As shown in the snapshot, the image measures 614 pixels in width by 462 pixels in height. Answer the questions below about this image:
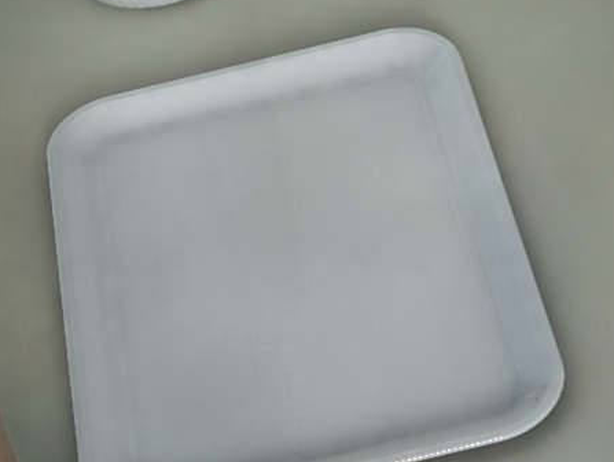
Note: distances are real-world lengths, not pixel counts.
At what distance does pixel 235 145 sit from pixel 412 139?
0.083 meters

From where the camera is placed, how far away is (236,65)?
1059 mm

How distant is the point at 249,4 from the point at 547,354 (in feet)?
0.976

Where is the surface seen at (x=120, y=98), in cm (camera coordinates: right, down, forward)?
(-8.8, -6.2, 103.6)

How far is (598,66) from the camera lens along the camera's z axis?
3.314ft

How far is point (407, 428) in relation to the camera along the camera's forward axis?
2.859ft

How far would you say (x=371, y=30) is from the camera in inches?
41.68

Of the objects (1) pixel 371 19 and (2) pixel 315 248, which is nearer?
(2) pixel 315 248

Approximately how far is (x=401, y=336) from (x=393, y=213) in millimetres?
73

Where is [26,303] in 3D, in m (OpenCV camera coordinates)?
(-0.123, 0.032, 0.966)

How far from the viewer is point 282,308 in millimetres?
932

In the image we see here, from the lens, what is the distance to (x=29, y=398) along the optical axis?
0.924 meters

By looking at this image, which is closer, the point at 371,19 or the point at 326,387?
the point at 326,387

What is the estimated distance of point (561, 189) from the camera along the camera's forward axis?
0.957 metres

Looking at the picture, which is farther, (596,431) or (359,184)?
(359,184)

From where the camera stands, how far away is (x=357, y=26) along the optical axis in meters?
1.063

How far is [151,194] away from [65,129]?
0.195ft
